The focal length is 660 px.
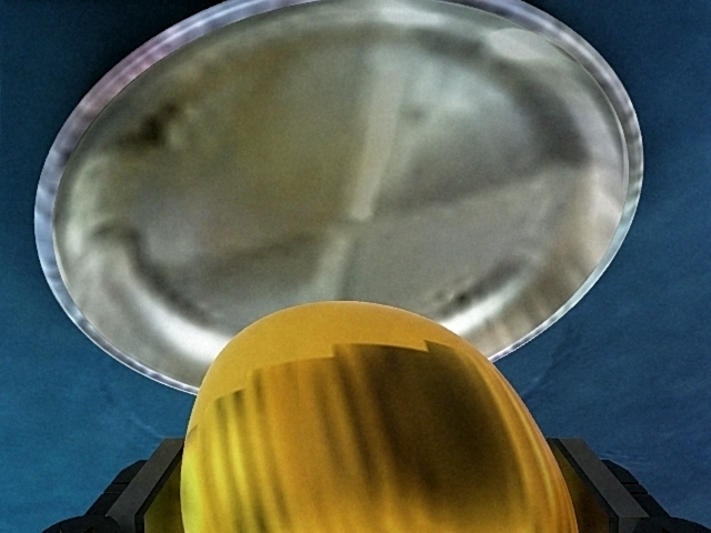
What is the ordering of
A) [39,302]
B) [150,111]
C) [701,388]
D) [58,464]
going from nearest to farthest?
[150,111]
[39,302]
[58,464]
[701,388]

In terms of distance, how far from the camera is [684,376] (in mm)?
266

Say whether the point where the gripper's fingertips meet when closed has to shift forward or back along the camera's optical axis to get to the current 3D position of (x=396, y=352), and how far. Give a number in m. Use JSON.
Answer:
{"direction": "back", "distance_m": 0.033}

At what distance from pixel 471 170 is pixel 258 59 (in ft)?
0.196

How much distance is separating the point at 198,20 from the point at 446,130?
6.4 centimetres

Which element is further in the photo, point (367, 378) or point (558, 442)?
point (558, 442)

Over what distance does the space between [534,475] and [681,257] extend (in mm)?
122

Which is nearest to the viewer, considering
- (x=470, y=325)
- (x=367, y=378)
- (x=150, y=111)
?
(x=367, y=378)

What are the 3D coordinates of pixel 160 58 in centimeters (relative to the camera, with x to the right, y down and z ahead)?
(-3.4, -3.6, 11.3)

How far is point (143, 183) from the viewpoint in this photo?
0.150m

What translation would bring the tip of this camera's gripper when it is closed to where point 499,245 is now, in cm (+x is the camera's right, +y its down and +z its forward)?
(3.7, -5.3, 3.6)

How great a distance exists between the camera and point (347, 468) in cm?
10.3

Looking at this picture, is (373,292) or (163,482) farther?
(373,292)

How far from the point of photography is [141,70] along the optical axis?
11.4 centimetres

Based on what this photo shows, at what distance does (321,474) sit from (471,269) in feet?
0.333

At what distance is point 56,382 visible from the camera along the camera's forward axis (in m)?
0.206

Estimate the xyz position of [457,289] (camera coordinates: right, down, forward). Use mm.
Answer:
(31, 7, 197)

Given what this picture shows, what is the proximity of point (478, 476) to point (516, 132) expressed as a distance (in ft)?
0.275

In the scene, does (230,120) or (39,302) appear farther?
(39,302)

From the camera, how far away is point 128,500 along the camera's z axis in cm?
11.5

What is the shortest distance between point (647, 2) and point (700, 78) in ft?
0.092

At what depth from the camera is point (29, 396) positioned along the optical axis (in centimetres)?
21.0

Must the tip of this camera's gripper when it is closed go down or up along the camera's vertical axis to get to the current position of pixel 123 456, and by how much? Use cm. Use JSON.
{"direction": "down", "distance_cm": 2.5}

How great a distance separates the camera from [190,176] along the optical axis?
5.91 inches

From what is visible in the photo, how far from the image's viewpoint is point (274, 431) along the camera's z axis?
0.109 meters

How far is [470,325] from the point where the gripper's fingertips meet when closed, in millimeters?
72

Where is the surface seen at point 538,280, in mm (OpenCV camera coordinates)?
(53, 4, 192)
